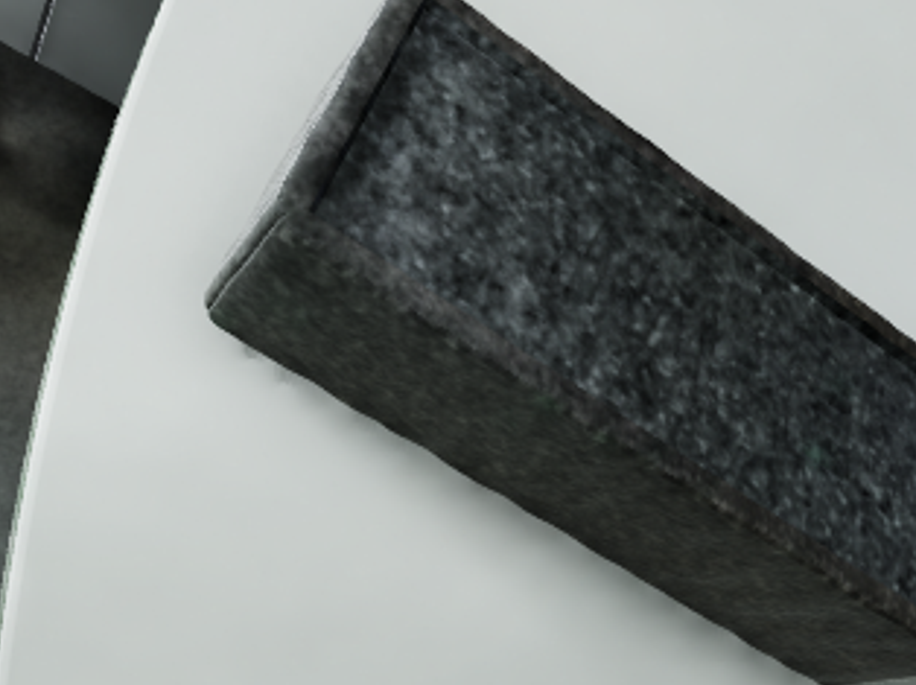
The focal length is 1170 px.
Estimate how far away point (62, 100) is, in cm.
132.9
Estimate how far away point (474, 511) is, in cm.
17.8
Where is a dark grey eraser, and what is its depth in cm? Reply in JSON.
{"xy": [844, 485], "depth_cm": 17.6}
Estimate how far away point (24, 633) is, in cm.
14.1
